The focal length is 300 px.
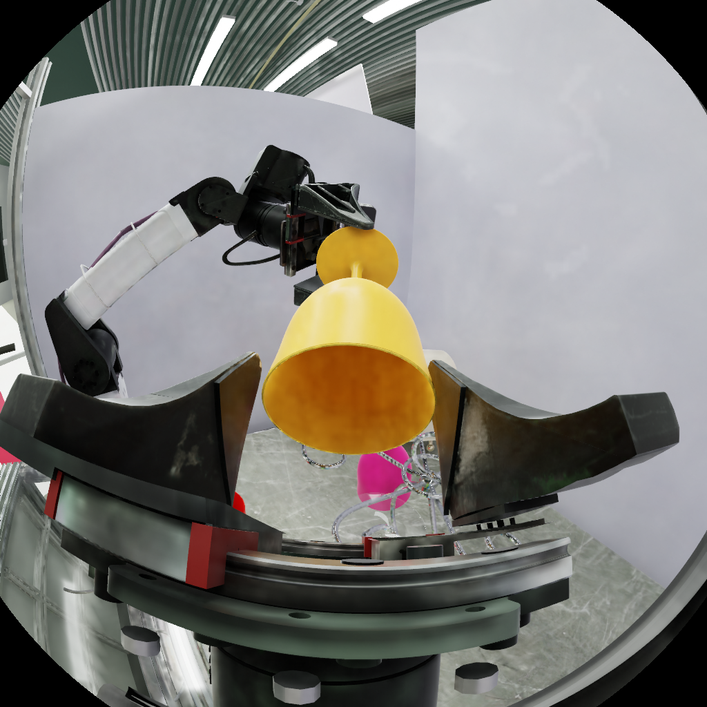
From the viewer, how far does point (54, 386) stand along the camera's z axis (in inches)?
1.31

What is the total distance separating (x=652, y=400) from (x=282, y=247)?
0.30 meters

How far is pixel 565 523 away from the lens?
0.50m

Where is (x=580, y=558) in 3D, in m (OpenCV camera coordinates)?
(0.499, 0.451, 0.400)

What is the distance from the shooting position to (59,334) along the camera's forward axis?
213mm

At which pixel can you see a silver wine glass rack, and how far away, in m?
[430,481], 0.256 m

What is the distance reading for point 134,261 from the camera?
258 millimetres

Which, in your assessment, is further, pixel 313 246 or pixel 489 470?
pixel 313 246

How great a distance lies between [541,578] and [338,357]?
191 millimetres

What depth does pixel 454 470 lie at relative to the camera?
11.0 cm

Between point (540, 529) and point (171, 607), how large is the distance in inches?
29.75

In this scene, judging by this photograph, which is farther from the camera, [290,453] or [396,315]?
[290,453]

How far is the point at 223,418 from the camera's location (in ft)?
0.35

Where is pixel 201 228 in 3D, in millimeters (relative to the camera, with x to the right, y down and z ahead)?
(-172, -141, 285)

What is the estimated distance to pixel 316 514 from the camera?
0.55 meters

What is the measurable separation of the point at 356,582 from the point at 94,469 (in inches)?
1.45

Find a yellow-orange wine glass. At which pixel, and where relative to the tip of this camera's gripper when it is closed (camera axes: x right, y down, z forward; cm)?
(341,335), offset (0.0, -0.6, -2.7)

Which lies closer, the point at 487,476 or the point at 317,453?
the point at 487,476

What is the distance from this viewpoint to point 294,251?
294mm
